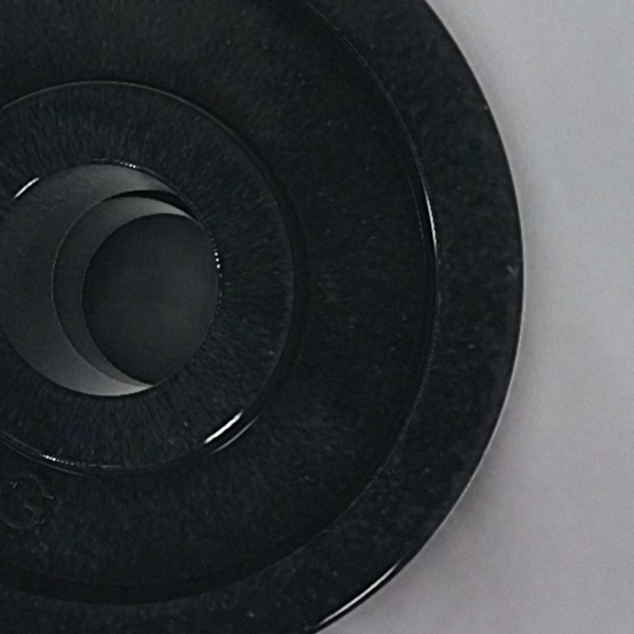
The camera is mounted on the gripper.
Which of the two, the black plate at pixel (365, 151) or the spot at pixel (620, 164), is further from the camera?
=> The spot at pixel (620, 164)
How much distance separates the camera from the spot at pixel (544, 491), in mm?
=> 107 mm
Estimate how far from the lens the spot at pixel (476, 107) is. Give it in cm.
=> 8.1 cm
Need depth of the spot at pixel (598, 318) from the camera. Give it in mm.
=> 107 mm
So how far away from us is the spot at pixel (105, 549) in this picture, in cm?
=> 8.9 cm
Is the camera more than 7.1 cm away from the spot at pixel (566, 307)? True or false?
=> True
